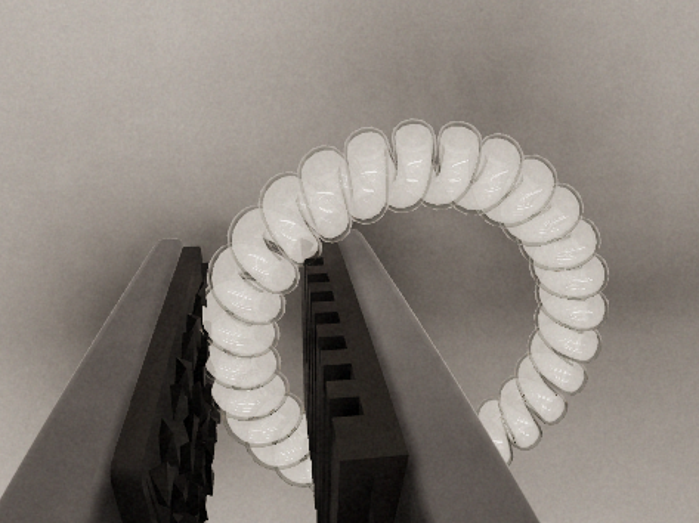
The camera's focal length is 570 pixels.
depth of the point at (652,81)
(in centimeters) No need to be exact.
About 8 centimeters.

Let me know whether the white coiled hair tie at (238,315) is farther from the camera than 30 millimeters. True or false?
True.

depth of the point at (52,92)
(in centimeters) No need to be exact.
About 7 centimeters.

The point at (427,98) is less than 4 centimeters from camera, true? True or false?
False.

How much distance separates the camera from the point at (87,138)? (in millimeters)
About 75 millimeters.

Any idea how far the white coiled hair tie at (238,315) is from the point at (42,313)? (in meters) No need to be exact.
About 0.05 meters.

